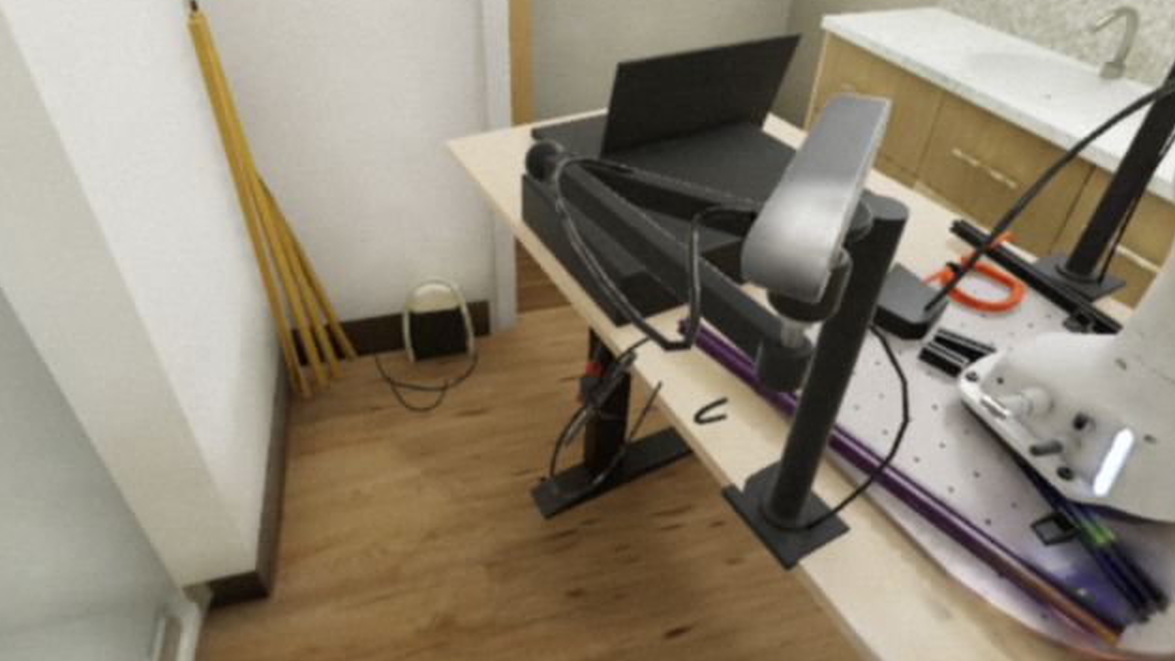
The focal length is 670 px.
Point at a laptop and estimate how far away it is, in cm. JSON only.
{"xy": [671, 113], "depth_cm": 111.3}
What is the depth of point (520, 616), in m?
1.36
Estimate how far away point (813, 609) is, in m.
1.38
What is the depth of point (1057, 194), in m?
1.41
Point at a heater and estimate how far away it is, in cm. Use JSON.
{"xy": [442, 307], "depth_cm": 187.7}
